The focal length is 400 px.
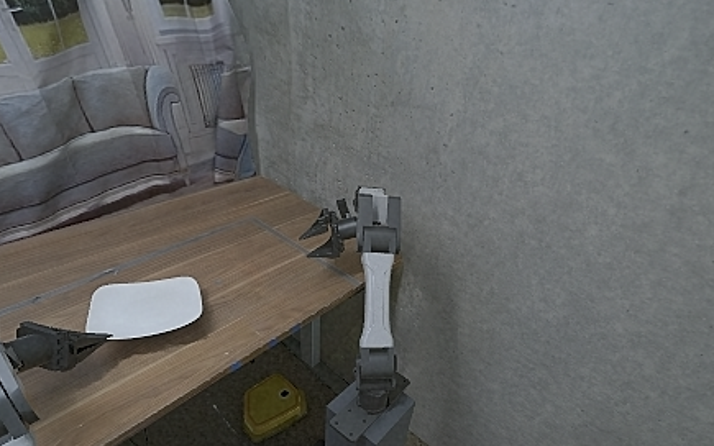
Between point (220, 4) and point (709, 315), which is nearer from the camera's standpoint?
point (709, 315)

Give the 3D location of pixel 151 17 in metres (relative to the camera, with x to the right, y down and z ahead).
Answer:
(-0.510, -0.525, 1.341)

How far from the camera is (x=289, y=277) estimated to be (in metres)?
1.219

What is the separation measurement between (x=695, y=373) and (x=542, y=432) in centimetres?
54.0

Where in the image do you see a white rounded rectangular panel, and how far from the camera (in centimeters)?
[122,312], 101.0 centimeters

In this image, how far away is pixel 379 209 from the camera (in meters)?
0.905

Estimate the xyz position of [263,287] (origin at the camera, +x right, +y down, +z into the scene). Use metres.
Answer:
(-0.230, 0.198, 1.176)

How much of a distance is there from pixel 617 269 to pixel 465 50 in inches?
24.91

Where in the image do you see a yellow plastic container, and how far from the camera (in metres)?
(286, 405), 1.712 metres

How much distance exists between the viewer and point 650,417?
2.852 feet

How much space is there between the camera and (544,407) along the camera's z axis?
3.646 feet

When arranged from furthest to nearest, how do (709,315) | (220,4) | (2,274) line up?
(220,4)
(2,274)
(709,315)

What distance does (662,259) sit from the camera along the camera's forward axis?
772 mm

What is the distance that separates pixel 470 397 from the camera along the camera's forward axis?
1337mm

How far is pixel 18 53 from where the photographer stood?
3.777 feet

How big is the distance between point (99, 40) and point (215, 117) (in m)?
0.337

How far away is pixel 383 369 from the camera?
784 millimetres

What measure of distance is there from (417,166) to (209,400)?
54.76 inches
